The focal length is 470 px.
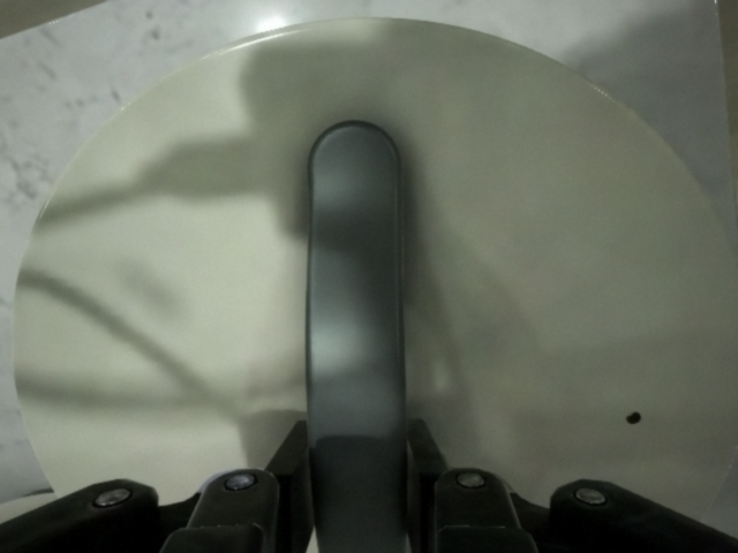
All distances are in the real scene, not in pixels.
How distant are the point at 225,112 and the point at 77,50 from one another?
13.3 cm

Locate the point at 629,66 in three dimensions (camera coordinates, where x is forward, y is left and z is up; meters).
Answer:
(0.181, -0.099, 0.080)

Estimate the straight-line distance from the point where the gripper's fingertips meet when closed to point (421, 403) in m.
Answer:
0.021

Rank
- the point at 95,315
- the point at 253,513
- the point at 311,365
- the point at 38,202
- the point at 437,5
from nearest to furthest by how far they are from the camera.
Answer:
the point at 253,513 < the point at 311,365 < the point at 95,315 < the point at 437,5 < the point at 38,202

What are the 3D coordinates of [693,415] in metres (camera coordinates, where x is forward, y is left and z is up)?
(0.126, -0.086, -0.037)

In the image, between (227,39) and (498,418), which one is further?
(227,39)

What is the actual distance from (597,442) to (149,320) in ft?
0.412

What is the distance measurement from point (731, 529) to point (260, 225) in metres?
0.267

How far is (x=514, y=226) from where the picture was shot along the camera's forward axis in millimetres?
113

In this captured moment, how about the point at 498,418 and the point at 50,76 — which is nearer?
the point at 498,418

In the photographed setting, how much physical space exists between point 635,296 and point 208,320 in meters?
0.109

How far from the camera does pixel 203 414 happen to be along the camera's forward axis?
134 millimetres

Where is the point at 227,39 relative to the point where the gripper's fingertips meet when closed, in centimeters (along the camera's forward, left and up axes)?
(6.1, 5.4, 14.2)

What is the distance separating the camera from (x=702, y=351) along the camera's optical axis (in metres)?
0.120

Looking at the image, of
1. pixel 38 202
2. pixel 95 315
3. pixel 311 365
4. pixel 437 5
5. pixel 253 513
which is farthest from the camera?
pixel 38 202

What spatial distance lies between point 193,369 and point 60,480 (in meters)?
0.060

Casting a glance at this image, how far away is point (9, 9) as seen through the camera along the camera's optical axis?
3.590ft

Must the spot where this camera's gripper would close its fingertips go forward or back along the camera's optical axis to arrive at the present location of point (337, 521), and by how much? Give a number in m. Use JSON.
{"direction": "back", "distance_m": 0.022}

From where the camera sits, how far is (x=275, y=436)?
0.441 feet

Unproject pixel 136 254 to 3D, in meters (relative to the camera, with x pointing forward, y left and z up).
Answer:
(0.120, 0.059, 0.006)

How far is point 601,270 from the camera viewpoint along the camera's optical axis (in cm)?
11.5

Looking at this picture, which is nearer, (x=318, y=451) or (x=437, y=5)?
(x=318, y=451)

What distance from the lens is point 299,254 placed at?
0.387 ft

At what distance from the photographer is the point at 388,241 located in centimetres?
10.5

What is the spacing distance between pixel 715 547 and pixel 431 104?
0.300ft

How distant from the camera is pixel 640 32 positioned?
0.177 meters

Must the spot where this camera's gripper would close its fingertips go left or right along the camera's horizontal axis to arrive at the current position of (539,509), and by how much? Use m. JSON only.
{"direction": "right", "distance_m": 0.032}
